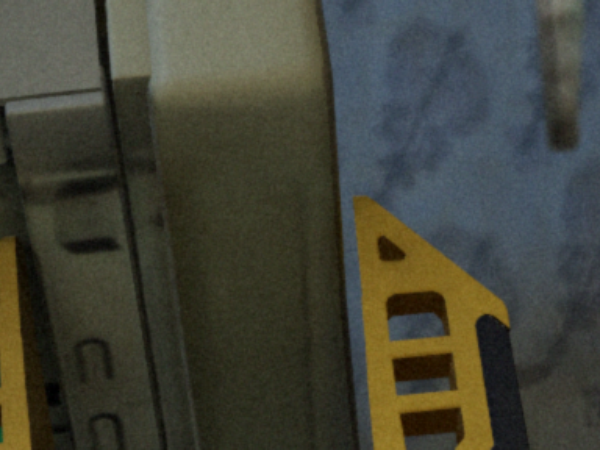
The point at (228,317) sits 21.8 inches from the camera.
The real-world distance between the point at (172,299) and the point at (228,317) is approximately 0.5 inches.
The distance from the camera to the point at (125,274) comes out to 21.5 inches.
The distance of the point at (378,321) from the point at (24,357) is about 2.5 inches.
The estimated depth of the point at (378,321) from the camera is 20.6 inches.
The z-distance from the camera to the point at (277,72) is 20.0 inches.
Relative to the camera, the point at (172,299) sits at a depth of 22.0 inches.
